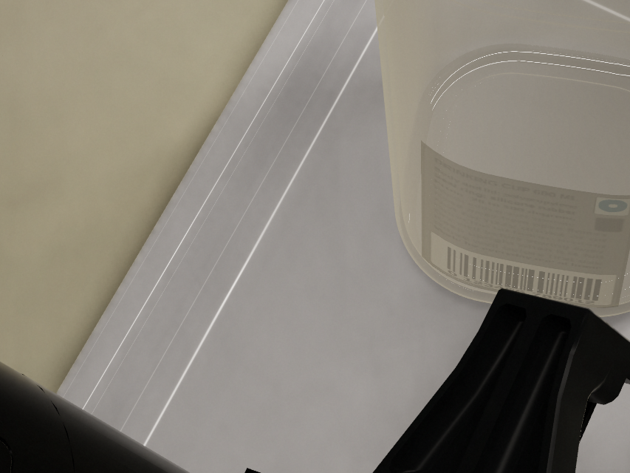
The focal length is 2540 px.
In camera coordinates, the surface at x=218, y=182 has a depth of 51 cm.
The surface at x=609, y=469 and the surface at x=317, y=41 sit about 11 cm from each other.
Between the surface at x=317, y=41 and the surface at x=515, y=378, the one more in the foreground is the surface at x=515, y=378.
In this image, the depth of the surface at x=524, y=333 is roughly 41 cm.
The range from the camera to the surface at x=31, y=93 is 53 cm.
